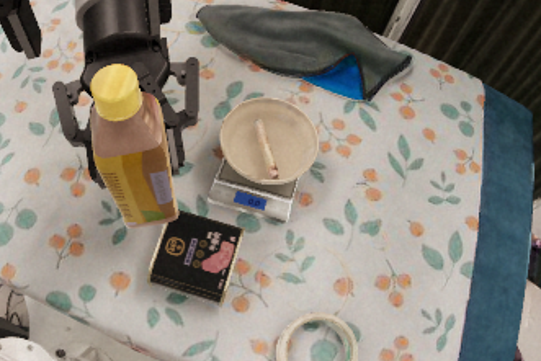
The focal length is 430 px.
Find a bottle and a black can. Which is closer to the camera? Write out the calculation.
Bottle: pixel (123, 152), depth ≈ 29.4 cm
Black can: pixel (187, 240), depth ≈ 47.4 cm
Depths: 29.4 < 47.4
Closer to the camera: bottle
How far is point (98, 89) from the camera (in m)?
0.251
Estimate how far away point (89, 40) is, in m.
0.347
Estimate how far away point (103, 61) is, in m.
0.361
